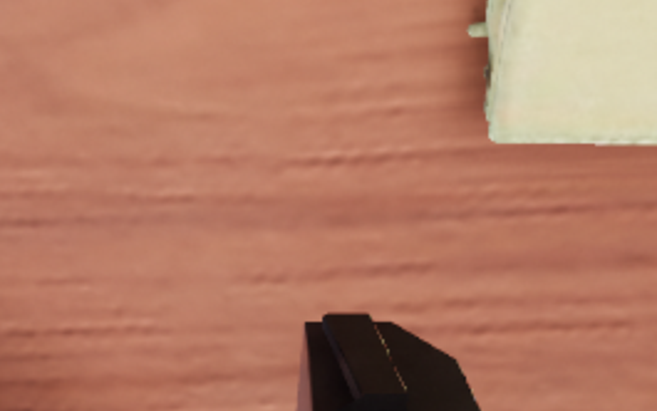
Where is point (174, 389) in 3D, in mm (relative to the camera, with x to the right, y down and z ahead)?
(-22, 26, 242)

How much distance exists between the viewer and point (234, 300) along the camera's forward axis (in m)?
0.230

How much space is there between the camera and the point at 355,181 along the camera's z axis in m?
0.217

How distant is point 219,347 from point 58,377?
2.3 centimetres

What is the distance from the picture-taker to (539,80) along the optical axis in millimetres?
195

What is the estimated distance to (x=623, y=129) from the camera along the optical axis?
0.201 metres

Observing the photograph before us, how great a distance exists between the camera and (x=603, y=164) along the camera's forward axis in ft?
0.715

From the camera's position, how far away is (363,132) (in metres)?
0.211

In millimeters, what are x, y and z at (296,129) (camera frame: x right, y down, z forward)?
(-4, -9, 210)

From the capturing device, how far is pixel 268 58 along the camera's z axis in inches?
7.94

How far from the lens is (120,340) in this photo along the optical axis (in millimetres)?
234

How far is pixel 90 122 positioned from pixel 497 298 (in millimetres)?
62

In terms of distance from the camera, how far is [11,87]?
202 mm

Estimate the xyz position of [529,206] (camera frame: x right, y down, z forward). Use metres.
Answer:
(0.025, 0.000, 0.222)
